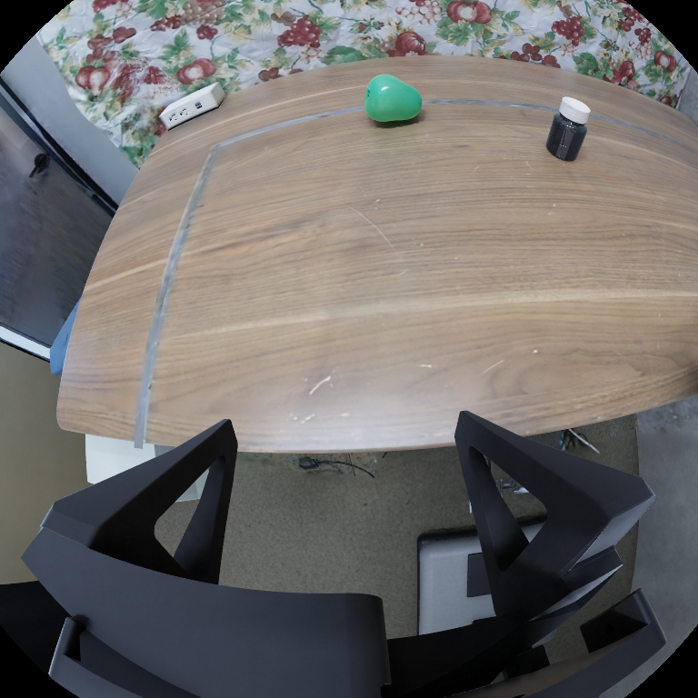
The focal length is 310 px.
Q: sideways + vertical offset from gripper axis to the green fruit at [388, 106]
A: 6.2 cm right, 21.8 cm up.
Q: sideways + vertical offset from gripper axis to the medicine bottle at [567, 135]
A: 27.2 cm right, 20.3 cm up.
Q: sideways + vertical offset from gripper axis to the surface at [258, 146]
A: 11.8 cm left, 18.3 cm up.
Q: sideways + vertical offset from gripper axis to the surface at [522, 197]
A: 19.5 cm right, 10.7 cm up.
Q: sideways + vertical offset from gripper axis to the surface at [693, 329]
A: 38.0 cm right, 1.9 cm up.
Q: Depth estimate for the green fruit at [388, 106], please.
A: Around 29.5 cm.
